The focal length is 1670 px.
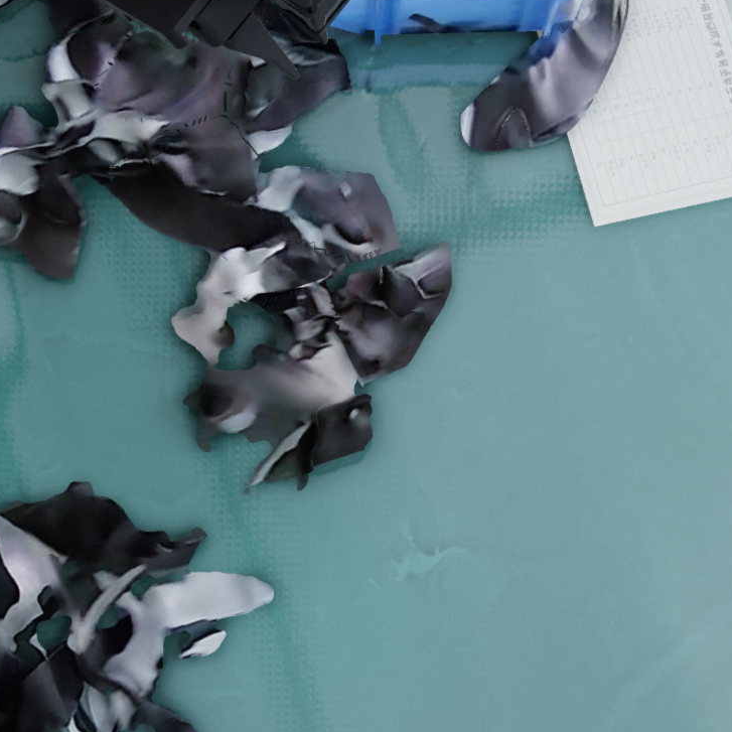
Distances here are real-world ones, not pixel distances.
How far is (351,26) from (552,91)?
0.125 metres

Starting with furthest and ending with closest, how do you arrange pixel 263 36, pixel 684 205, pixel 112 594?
pixel 684 205 → pixel 112 594 → pixel 263 36

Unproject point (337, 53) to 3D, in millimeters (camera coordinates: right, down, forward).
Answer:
(-17, -185, 1000)

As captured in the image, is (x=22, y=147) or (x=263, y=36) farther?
(x=22, y=147)

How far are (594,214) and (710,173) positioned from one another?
73 millimetres

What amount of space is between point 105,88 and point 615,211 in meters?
0.308

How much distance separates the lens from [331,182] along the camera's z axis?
984 millimetres

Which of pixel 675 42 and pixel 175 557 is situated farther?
pixel 675 42

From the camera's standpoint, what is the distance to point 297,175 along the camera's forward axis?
98.0cm

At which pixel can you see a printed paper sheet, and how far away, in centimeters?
(594, 210), 99.0 centimeters

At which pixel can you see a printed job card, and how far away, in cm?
(669, 54), 101.0 cm

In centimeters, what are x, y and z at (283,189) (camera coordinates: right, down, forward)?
(-4.8, -10.3, 98.6)

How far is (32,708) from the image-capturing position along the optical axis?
91.4 centimetres

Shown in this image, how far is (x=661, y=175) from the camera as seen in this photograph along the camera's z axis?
3.262ft

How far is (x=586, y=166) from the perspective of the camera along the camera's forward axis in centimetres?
99.5

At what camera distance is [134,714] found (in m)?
0.912

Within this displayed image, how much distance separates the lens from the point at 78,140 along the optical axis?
0.976 meters

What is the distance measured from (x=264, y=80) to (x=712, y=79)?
0.874ft

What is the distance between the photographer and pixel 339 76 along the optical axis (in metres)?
1.002
